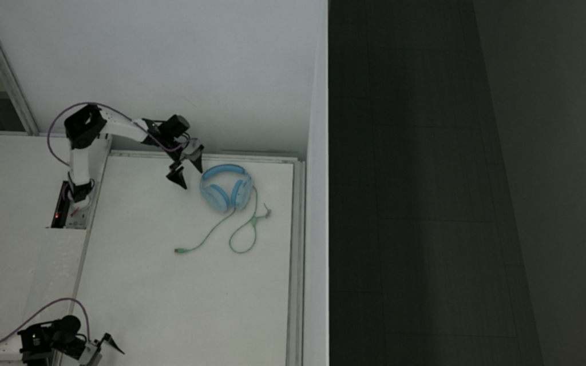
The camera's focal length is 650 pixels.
Q1. For this image, is the camera closer to the light blue headphones at (240, 201) or not, when compared with pixel (332, 311)? Return a boolean.
A1. true

Q2. Find the depth of pixel (545, 223). Tell me briefly.
A2. Pixel (545, 223) lies at roughly 291 cm from the camera.

Q3. Please tell me the depth of pixel (393, 347) as seen from the camera. Use a full sentence.
A3. The distance from the camera to pixel (393, 347) comes out to 289 cm.

Q4. Let me know whether pixel (27, 145) is farther from the camera than 400 cm. Return a boolean.
A4. false

Q5. camera to pixel (374, 334) distance pls
Tell me briefly.
A5. The z-distance from the camera to pixel (374, 334) is 292 cm.

